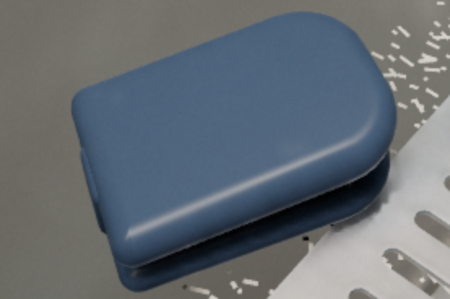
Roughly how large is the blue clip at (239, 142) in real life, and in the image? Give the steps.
True span ≈ 5.9 cm
Endpoints: (91, 197), (389, 88)
Span in the image = √((389 - 91)² + (197 - 88)²) = 317 px
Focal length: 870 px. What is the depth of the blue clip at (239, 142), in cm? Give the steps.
Depth = focal length · true span / span in the image = 870 · 5.9 / 317 = 16.2 cm
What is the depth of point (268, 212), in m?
0.16
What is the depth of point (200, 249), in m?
0.16
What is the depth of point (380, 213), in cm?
17.3
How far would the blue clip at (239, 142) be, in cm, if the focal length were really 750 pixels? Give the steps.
Depth = focal length · true span / span in the image = 750 · 5.9 / 317 = 14.0 cm
